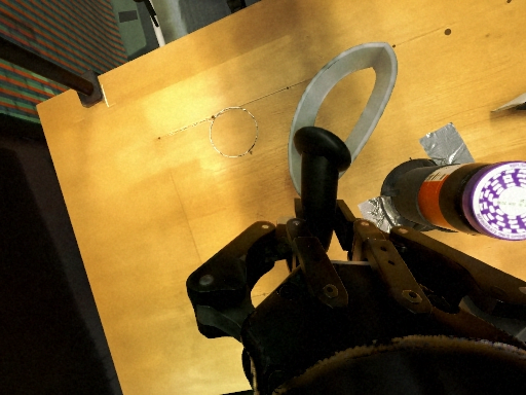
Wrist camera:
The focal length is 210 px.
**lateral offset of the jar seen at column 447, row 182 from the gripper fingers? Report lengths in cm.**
right: 13.6

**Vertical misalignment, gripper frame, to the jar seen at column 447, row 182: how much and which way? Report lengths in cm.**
up: 0.8

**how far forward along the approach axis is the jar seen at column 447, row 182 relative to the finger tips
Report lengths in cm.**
5.3

